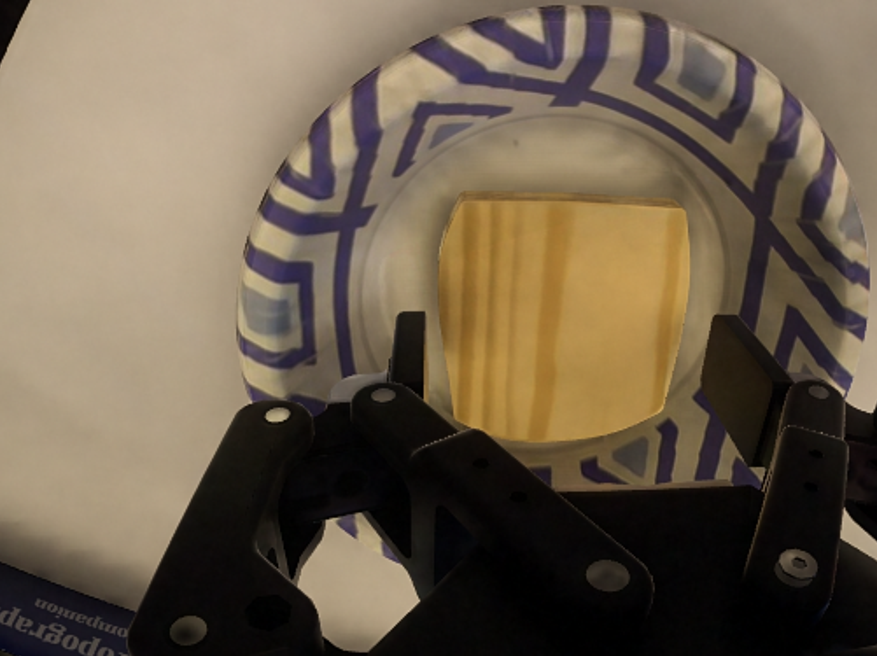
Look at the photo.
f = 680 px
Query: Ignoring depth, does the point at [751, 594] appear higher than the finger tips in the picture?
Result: No.
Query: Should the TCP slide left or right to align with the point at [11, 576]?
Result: Left.
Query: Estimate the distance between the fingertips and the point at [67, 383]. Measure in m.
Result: I'd put it at 0.154 metres.
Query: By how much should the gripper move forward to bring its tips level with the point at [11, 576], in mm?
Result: 9 millimetres or so.
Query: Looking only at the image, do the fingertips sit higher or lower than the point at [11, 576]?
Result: In the image, the fingertips appear higher than the point at [11, 576].
